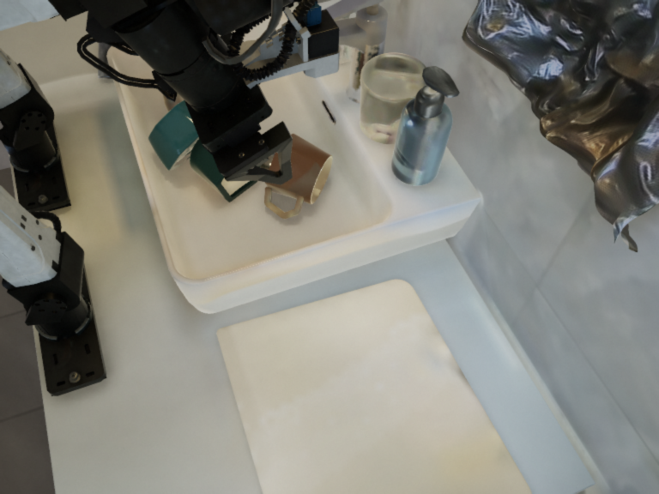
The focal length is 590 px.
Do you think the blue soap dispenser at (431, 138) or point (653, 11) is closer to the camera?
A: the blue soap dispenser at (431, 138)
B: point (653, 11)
B: point (653, 11)
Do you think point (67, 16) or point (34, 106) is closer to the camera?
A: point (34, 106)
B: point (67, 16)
B: point (67, 16)
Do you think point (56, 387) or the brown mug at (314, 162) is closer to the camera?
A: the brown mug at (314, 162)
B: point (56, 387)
B: point (56, 387)
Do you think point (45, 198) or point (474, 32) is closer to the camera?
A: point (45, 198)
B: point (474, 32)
B: point (474, 32)
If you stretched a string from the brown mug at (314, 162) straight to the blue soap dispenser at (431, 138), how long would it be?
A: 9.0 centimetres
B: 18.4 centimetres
B: 18.4 centimetres
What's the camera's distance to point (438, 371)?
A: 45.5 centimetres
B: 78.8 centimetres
B: 78.8 centimetres
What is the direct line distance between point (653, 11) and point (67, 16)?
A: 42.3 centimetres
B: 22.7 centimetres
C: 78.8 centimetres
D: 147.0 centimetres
A: 42.3 centimetres
